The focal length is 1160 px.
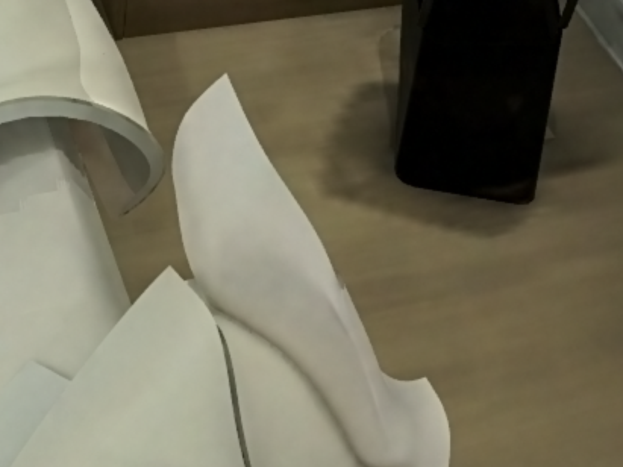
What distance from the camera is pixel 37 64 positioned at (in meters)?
1.80

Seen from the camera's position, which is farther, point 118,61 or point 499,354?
point 499,354

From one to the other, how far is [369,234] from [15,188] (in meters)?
1.10

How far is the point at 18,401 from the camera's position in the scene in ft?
4.90

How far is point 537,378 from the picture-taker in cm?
251.5

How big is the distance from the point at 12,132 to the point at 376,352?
994mm

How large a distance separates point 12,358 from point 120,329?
0.20 meters

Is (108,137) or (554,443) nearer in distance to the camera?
(108,137)

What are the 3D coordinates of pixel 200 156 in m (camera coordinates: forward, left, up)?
(1.460, 0.140, 0.097)

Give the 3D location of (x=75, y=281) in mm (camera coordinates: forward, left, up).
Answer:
(1636, 335, -68)

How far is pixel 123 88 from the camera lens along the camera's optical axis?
1.94m

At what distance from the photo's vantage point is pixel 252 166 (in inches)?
56.30

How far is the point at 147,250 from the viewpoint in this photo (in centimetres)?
253.0

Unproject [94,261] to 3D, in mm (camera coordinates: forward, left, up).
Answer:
(1693, 318, -41)

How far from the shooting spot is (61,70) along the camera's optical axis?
1824mm

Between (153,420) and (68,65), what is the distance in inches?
28.53

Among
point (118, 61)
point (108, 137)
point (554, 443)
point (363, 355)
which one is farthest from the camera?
point (554, 443)

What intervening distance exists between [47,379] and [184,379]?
0.26 m

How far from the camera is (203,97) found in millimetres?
1484

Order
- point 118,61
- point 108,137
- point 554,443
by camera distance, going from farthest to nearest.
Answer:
point 554,443
point 108,137
point 118,61

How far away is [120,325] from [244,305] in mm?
157

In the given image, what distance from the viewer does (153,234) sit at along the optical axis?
100.81 inches
